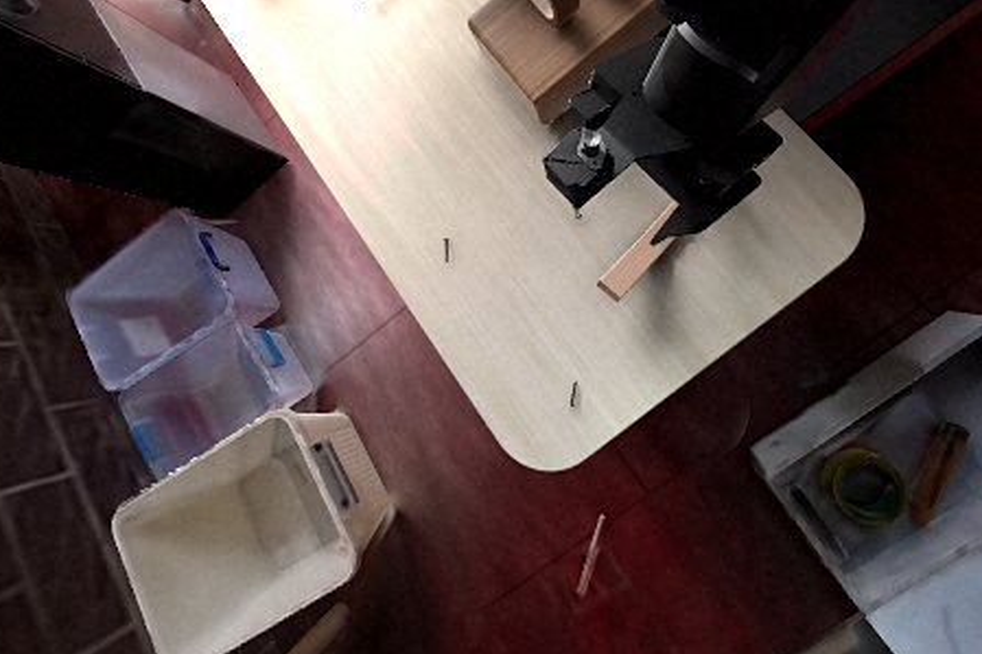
Operator: Find the depth of the beige basket. Tell me briefly.
Robot: Maybe 978 millimeters.
Operator: What is the width of the beige basket? Tell me briefly.
Robot: Roughly 322 millimeters.
Operator: Estimate the distance that separates the clear plastic bin at (191, 298) and the beige basket at (298, 519). Tell me briefly.
Robot: 597 millimeters
Operator: The clear plastic bin at (191, 298) vs the curved wooden hook at (554, 1), which is nearer the lens? Tell me briefly.
Robot: Looks like the curved wooden hook.
